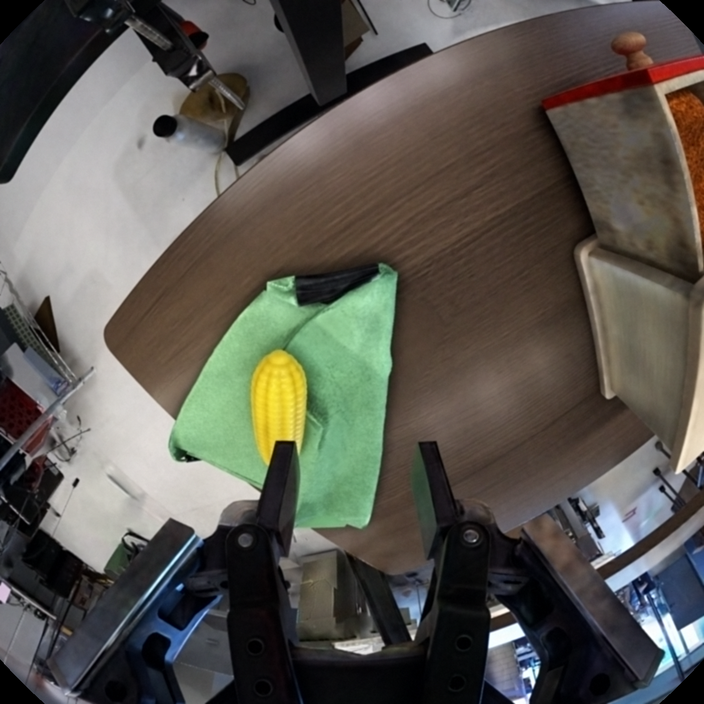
[request] How far into the scene is the yellow toy corn seen at (286, 388), counting from the camera? No need to be exact. Spell it out.
[reply] Seventeen centimetres.
[request] For this image, determine the depth of the flask seen at (169, 126). No need to be exact. Spell it out.
[reply] Forty-five centimetres.
[request] How far is the flask seen at (169, 126) to the yellow toy corn seen at (286, 388)? No need to be exact. Spell it out.
[reply] Sixty-two centimetres.
